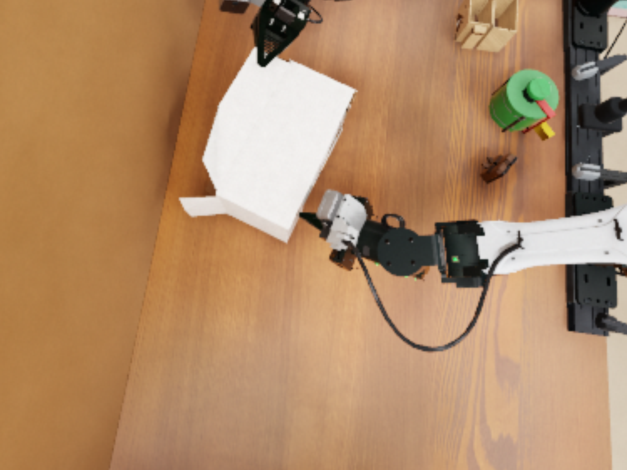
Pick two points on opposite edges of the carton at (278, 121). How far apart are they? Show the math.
Real span: about 26.8 cm
Opposite edges: (234, 217), (304, 66)
Apparent span = sqrt((304 - 234)^2 + (217 - 66)^2) = 166 px
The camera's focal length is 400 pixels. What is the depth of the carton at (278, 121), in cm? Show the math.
Depth = focal length * real span / apparent span = 400 * 26.8 / 166 = 64.6 cm
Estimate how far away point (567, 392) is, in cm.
68.3
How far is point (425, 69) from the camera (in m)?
0.809
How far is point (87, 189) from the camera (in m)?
0.461
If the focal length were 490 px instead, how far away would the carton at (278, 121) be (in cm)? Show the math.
Depth = focal length * real span / apparent span = 490 * 26.8 / 166 = 79.1 cm
